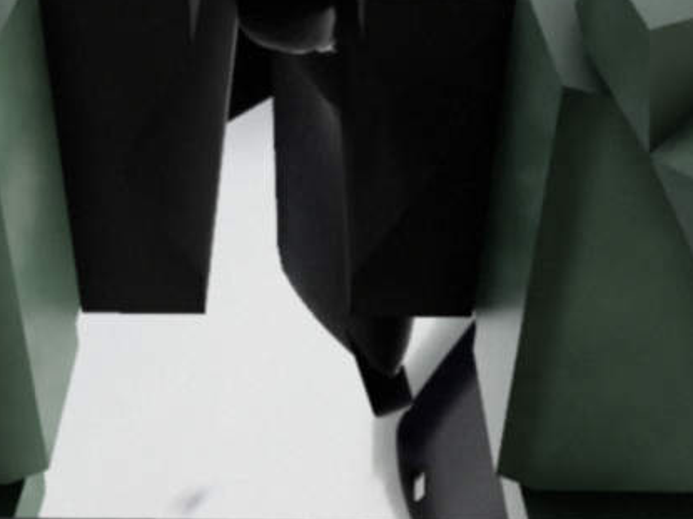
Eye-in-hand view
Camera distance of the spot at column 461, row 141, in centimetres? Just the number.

6.0

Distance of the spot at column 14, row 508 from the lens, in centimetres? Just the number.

5.7

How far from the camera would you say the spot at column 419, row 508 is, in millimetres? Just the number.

421

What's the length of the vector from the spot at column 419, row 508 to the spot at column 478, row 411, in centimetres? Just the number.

4.4

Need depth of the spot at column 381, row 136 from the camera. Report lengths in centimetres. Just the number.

7.1

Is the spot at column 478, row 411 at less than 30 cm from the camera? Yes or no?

no

